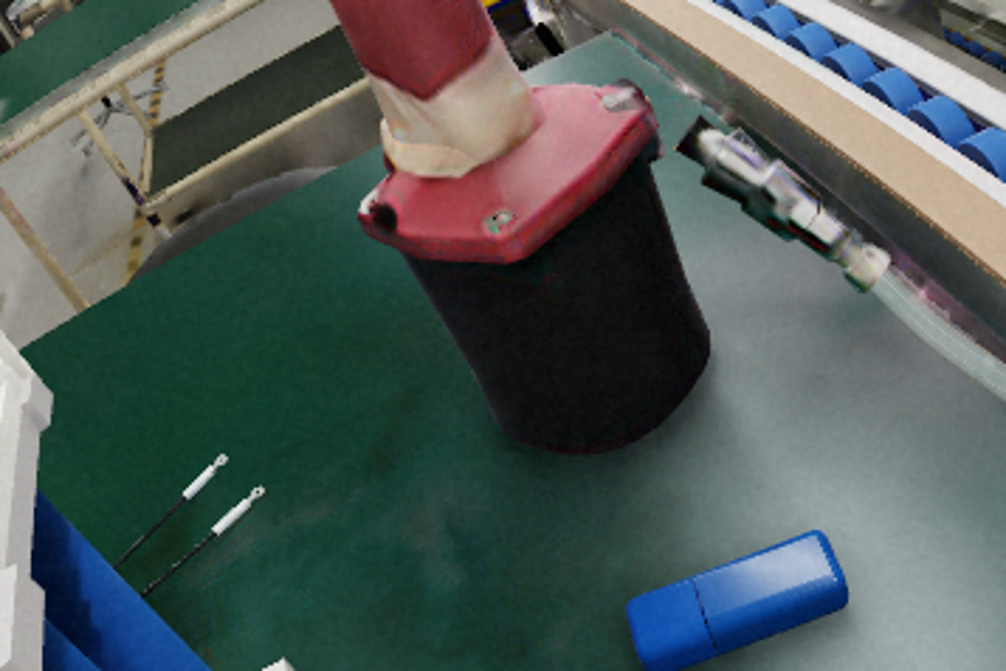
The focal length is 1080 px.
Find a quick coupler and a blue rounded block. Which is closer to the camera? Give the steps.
Quick coupler: pixel (770, 193), depth ≈ 31.6 cm
Blue rounded block: pixel (767, 601), depth ≈ 27.0 cm
Comparison: 27.0 < 31.6
Closer: blue rounded block
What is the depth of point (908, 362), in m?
0.324
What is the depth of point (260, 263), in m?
0.580
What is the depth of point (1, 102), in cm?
135.3
